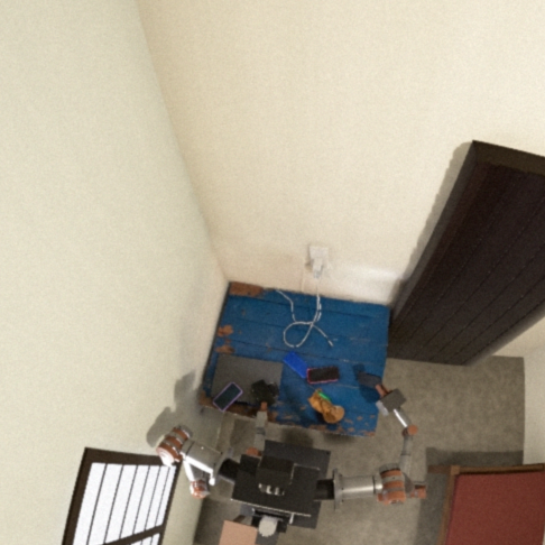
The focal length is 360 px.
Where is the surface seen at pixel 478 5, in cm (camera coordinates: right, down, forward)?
(50.2, -65.3, 60.4)

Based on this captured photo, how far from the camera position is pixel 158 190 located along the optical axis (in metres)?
1.231

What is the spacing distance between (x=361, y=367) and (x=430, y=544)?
157.5 centimetres

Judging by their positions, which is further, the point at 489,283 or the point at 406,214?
the point at 489,283

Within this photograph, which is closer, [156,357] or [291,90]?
[291,90]

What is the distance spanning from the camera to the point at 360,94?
953 millimetres

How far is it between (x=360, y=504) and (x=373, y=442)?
47.5cm

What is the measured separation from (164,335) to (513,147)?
1.496 m

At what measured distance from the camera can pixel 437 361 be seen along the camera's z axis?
8.299ft

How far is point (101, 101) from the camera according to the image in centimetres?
80.9

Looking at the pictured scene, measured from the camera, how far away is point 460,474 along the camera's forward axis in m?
1.740

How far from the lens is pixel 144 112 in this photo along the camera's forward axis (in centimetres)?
102.5

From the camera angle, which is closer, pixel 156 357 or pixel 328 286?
pixel 156 357

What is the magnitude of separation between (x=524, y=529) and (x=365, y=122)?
2491 millimetres

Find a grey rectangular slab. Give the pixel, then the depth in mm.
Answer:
(227, 372), 1931 mm

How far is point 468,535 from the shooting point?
1517 millimetres

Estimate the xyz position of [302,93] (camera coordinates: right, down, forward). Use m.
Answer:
(0.086, -0.544, 0.999)

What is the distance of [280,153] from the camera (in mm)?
1241
